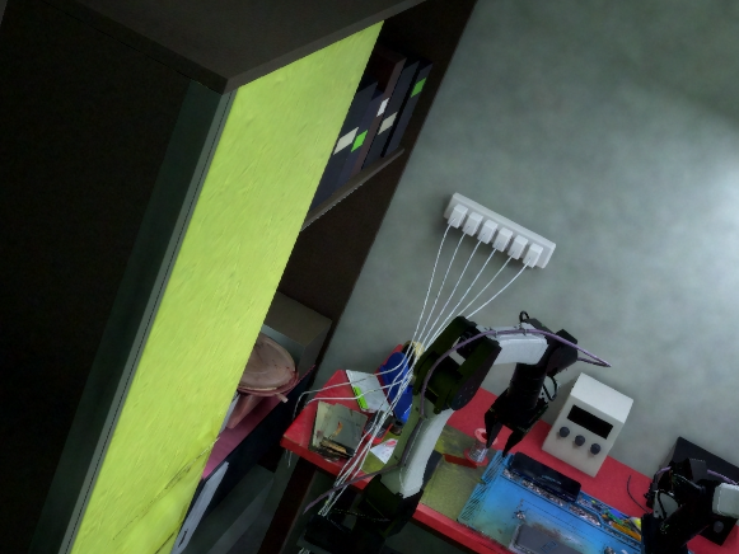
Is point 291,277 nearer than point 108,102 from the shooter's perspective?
No

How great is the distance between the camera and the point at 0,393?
1.734 meters

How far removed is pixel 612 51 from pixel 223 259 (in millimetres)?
1153

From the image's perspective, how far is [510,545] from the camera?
8.277ft

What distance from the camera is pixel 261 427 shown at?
9.528 feet

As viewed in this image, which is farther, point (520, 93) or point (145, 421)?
point (520, 93)

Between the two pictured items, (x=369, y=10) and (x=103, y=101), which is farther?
(x=369, y=10)

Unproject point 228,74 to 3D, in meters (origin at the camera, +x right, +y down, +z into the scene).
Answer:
(-0.155, -0.223, 1.489)

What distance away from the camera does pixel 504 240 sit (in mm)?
2799

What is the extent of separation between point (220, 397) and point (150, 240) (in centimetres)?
72.8

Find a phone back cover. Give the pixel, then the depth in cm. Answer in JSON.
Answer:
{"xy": [532, 543], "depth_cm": 253.2}

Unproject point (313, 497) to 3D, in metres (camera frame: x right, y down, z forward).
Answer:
(-0.133, 0.530, 3.273)

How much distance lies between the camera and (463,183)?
2.866m

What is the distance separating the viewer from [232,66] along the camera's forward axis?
59.53 inches

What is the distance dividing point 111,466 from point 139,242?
14.88 inches

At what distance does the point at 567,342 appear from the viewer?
2.319 m

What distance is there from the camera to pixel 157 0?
1603mm

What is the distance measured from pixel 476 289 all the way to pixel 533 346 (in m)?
0.673

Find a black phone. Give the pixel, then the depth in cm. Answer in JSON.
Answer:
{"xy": [534, 473], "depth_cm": 274.1}

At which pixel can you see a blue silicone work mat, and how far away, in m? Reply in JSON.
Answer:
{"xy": [499, 494], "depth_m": 2.660}
